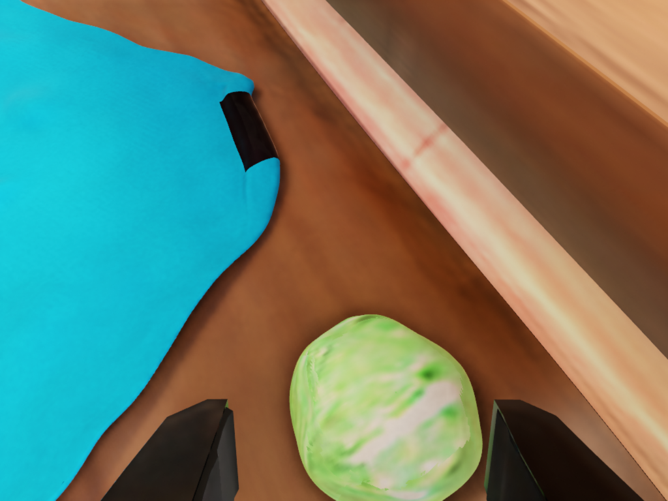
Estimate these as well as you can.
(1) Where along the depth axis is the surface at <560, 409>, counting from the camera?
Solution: approx. 16.1cm
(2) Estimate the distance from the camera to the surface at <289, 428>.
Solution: approx. 15.7cm
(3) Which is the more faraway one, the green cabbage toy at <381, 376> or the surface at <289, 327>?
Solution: the surface at <289, 327>
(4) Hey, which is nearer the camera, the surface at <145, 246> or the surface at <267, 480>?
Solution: the surface at <267, 480>
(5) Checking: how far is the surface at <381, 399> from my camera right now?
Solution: approx. 13.1cm
